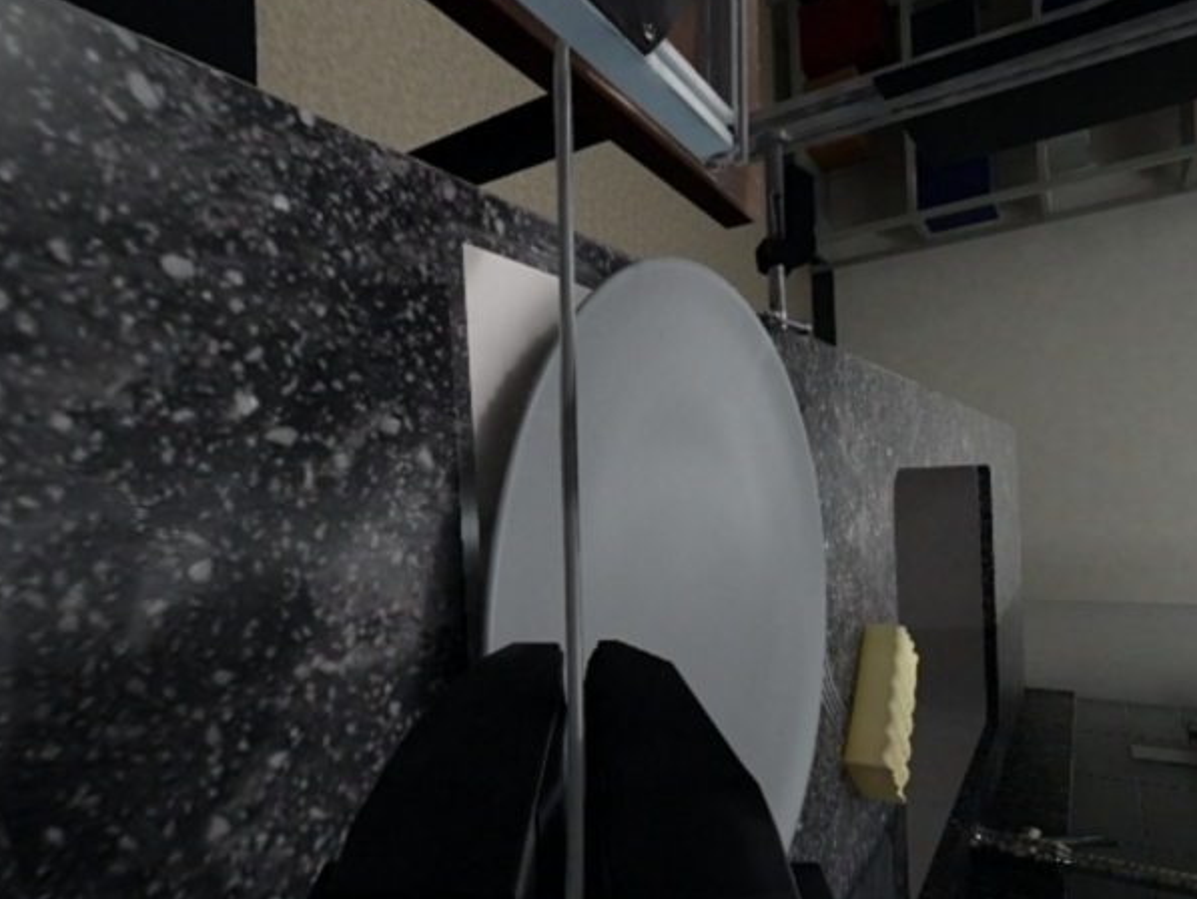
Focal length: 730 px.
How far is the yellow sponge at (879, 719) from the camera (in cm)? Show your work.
Actual size ≈ 11.7 cm
Opposite edges: (872, 798), (888, 626)
Size in the image = √((888 − 872)² + (798 − 626)²) = 173 px
Distance from the camera = focal length × actual size / size in the image = 730 × 11.7 / 173 = 49.4 cm
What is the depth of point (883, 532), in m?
0.589
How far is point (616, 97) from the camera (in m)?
0.314
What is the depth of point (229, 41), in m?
0.606
